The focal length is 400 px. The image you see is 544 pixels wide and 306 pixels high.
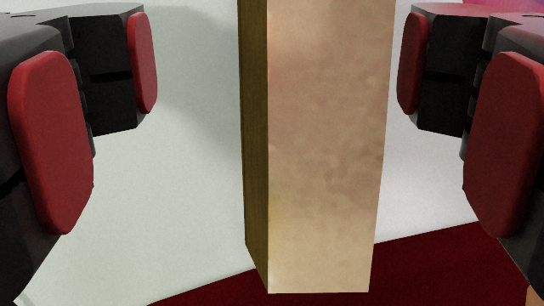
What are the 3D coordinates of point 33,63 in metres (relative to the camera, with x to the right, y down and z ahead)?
(-0.042, -0.016, 0.070)

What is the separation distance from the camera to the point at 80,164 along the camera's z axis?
0.291ft

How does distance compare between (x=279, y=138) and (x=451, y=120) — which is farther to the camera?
(x=279, y=138)

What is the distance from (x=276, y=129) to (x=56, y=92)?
90mm

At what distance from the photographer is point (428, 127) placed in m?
0.136

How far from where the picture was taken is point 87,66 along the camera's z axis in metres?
0.124

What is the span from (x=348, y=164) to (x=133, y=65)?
0.288ft

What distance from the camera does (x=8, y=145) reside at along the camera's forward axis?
0.065 metres

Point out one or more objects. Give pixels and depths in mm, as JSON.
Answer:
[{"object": "long brown cardboard container", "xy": [314, 246], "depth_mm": 170}]

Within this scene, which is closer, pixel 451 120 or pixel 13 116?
pixel 13 116

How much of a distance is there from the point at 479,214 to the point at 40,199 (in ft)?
0.284

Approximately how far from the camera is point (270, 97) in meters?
0.153

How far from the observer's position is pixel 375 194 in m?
0.164

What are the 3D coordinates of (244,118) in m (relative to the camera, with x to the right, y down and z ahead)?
(-0.014, -0.017, 0.200)

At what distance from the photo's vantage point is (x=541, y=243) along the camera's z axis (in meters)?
0.067

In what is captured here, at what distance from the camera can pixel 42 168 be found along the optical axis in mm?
70

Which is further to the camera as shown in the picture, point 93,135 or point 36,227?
point 93,135

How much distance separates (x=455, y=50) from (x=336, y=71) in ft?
0.140
